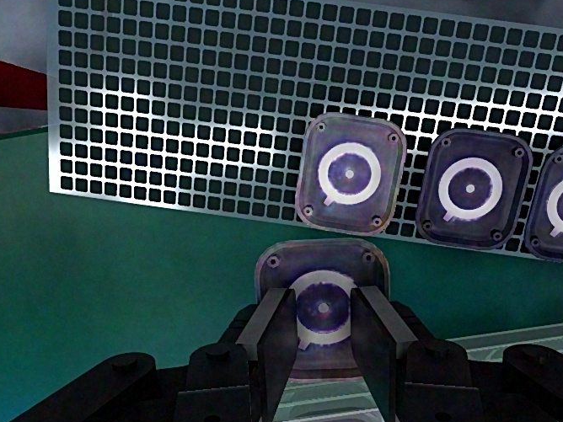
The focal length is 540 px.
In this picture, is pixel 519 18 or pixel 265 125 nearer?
pixel 265 125

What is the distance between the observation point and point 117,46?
20.3 centimetres

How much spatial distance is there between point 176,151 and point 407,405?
0.150 metres

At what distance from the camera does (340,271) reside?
0.153 metres

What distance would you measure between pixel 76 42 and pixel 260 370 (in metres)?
0.145

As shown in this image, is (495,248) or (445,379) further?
(495,248)

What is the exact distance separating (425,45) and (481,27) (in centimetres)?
2.0

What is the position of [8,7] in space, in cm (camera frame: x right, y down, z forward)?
(-44.3, -33.0, 92.4)

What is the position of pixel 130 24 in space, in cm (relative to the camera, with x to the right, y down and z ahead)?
(-5.4, -6.6, 20.1)

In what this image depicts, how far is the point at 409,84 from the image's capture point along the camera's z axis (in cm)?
19.7

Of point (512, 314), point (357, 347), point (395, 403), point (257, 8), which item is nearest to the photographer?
point (395, 403)

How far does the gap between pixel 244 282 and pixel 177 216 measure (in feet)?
0.126

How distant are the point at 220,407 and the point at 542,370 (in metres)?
0.061

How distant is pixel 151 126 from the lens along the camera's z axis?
209 millimetres

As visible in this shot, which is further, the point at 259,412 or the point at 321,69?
the point at 321,69

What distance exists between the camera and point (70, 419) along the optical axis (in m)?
0.094

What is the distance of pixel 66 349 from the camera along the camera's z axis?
0.792 ft

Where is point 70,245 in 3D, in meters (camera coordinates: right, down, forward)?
(-0.087, 0.015, 0.228)

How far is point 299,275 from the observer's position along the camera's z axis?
0.155 meters

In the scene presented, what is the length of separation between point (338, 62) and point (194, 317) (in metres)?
0.119

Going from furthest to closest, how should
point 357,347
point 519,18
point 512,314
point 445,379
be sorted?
1. point 519,18
2. point 512,314
3. point 357,347
4. point 445,379

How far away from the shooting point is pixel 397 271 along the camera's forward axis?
8.57 inches

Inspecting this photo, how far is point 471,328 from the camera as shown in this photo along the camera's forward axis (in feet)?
0.725
